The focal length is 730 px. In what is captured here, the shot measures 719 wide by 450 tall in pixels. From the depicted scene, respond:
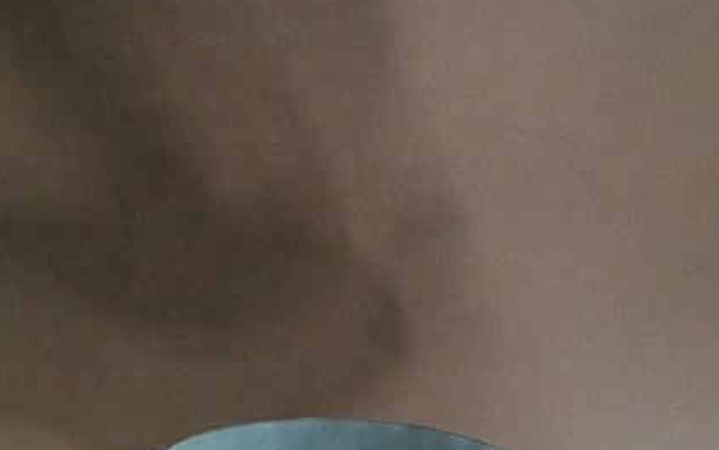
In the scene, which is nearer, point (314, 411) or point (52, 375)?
point (52, 375)

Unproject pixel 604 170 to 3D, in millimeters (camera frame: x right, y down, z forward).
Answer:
(58, -13, 176)

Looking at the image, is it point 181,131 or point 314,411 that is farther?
point 314,411

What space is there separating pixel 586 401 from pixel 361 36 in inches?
5.89

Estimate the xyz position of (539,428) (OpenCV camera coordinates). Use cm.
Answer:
(5.9, 6.6, 24.1)

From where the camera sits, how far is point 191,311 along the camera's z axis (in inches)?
7.10

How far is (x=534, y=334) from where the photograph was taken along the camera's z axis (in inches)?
8.27

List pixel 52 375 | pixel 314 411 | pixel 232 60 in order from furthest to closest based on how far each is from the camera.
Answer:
pixel 314 411
pixel 52 375
pixel 232 60

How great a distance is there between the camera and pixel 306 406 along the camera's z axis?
212 mm

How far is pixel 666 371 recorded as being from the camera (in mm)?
234

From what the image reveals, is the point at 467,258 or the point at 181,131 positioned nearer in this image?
the point at 181,131

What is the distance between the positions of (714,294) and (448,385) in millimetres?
80

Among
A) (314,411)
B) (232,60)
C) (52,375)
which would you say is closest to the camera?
(232,60)

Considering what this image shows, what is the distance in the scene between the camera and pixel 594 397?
9.27 inches

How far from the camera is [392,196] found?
16.9 cm

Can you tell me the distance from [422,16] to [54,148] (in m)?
0.078

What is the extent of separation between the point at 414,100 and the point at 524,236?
0.052 m

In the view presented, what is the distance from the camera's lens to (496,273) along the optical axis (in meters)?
0.192

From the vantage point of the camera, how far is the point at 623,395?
0.780 ft

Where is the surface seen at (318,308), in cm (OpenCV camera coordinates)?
(-1.1, 2.1, 18.8)

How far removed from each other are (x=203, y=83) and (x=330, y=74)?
0.083 feet

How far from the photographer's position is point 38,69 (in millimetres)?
134
